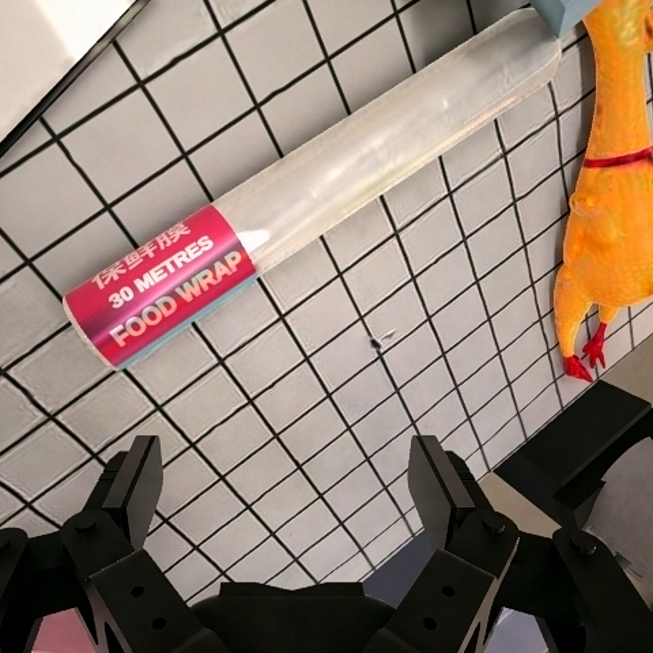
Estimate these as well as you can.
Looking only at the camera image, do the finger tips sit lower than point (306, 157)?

yes

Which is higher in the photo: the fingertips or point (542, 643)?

the fingertips

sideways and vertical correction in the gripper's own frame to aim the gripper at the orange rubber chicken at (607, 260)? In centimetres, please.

right by 24.0 centimetres, up by 2.3 centimetres

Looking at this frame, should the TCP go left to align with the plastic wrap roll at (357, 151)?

no

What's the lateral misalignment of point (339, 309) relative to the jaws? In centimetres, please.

right by 4.0 centimetres

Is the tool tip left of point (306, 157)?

yes

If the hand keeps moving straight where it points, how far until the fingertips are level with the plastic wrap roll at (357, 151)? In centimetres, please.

11.4 centimetres

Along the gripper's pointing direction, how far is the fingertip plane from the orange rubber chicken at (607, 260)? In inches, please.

7.9 inches

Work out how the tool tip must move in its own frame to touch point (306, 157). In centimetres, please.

right by 1.3 centimetres, up by 9.6 centimetres, forward by 11.3 centimetres

